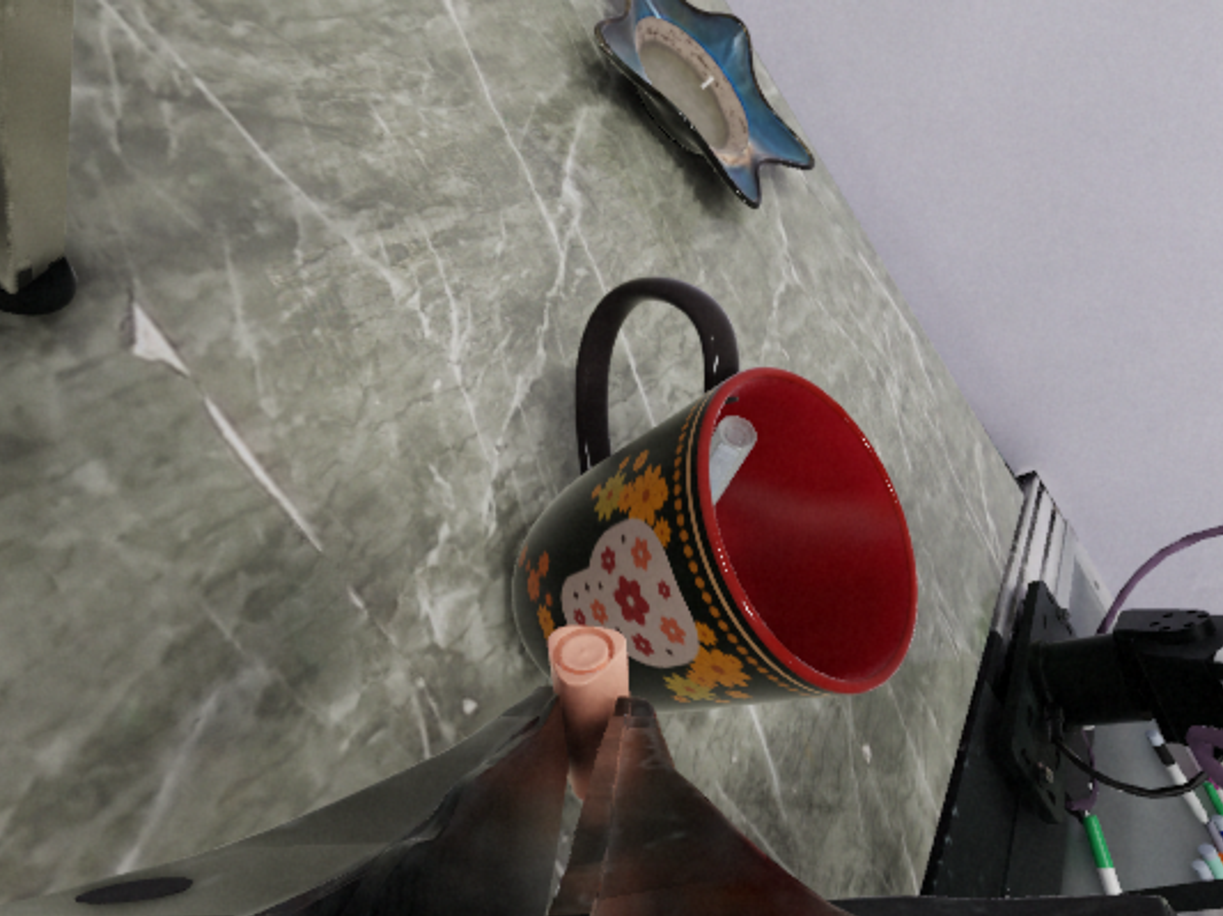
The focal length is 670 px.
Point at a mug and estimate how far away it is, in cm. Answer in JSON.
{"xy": [845, 616], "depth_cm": 24.8}
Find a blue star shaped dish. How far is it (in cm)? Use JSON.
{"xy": [661, 49], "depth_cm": 50.0}
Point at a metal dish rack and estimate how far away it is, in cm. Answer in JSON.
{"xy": [21, 143], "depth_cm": 15.3}
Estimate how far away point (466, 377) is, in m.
0.296
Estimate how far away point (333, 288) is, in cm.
26.9
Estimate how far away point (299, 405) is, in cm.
24.4
